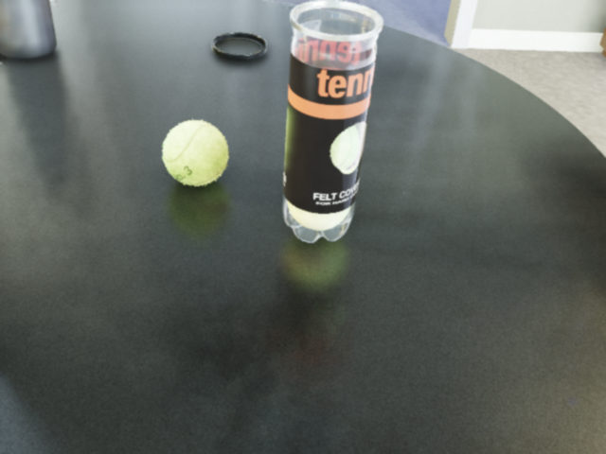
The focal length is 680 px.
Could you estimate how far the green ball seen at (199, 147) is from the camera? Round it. 27 in.
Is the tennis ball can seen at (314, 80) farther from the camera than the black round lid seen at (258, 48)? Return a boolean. False
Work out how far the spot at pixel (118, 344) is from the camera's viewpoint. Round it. 22 in.
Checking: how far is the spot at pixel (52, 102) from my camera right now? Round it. 33 in.
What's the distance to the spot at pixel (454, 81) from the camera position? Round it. 38 in.
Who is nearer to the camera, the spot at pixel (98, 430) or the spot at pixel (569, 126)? The spot at pixel (98, 430).
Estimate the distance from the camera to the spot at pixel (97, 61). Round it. 37 in.
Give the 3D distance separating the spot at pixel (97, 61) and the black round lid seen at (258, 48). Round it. 9 in.
